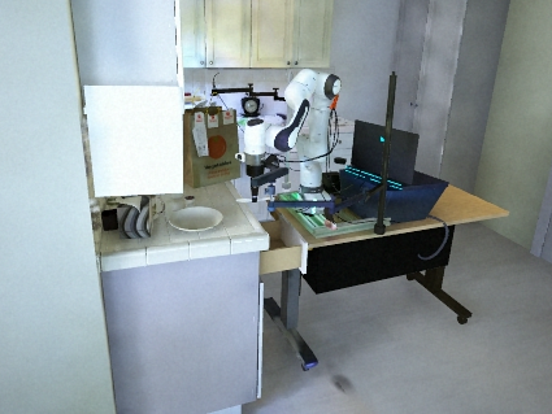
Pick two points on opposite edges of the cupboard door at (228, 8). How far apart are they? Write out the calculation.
Physical size ≈ 37.4 cm
Edge pixels: (205, 8), (250, 8)
Size in the image = 250 - 205 = 45 px
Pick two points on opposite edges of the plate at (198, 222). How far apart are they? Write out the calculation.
Physical size ≈ 21.9 cm
Edge pixels: (168, 218), (223, 218)
Size in the image = 223 - 168 = 55 px
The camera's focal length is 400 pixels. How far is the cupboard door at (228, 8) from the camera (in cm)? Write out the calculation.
Distance = focal length × physical size / size in the image = 400 × 37.4 / 45 = 332.4 cm
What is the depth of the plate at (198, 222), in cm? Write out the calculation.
Distance = focal length × physical size / size in the image = 400 × 21.9 / 55 = 159.3 cm
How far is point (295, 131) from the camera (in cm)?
163.8
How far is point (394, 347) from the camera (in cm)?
230.5
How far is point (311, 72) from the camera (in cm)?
177.0
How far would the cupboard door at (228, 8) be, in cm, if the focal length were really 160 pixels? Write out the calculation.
Distance = focal length × physical size / size in the image = 160 × 37.4 / 45 = 133.0 cm
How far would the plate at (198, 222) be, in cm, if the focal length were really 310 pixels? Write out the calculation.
Distance = focal length × physical size / size in the image = 310 × 21.9 / 55 = 123.4 cm
